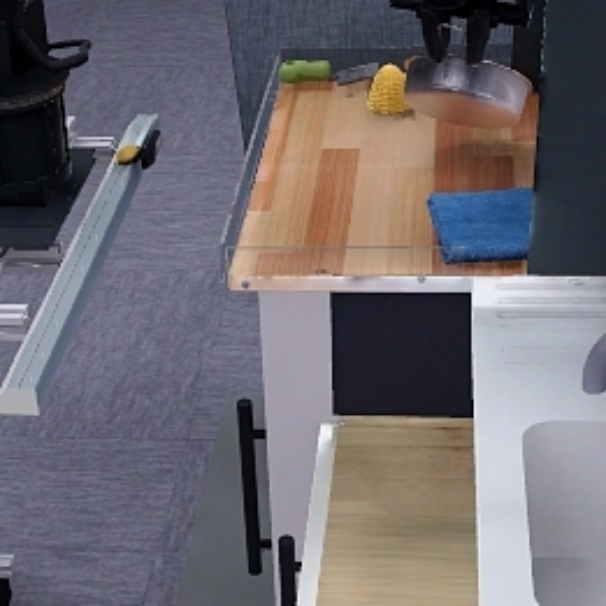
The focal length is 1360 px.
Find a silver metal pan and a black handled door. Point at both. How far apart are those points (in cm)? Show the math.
Silver metal pan: pixel (479, 105), depth ~ 102.1 cm
Black handled door: pixel (249, 442), depth ~ 106.0 cm
Gap in the image plane ~ 30.5 cm
Depth gap = 106.0 - 102.1 = 3.9 cm
Distance = sqrt(gap in the image plane**2 + depth gap**2) = sqrt(30.5**2 + 3.9**2) = 30.7 cm
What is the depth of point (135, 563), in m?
1.645
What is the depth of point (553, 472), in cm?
79.1
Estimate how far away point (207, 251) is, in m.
2.319
